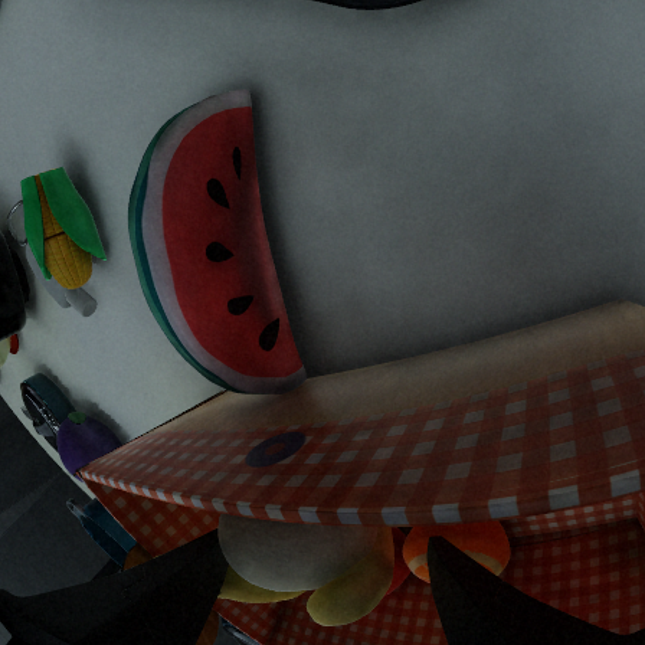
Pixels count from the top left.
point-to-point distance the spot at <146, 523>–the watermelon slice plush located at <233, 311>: 13.2 cm
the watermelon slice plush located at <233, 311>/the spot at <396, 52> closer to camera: the spot at <396, 52>
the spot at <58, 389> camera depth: 37.0 cm
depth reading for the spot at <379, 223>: 14.5 cm
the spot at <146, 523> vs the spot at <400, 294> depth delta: 2.5 cm
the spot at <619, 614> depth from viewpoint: 11.6 cm
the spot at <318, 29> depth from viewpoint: 11.7 cm
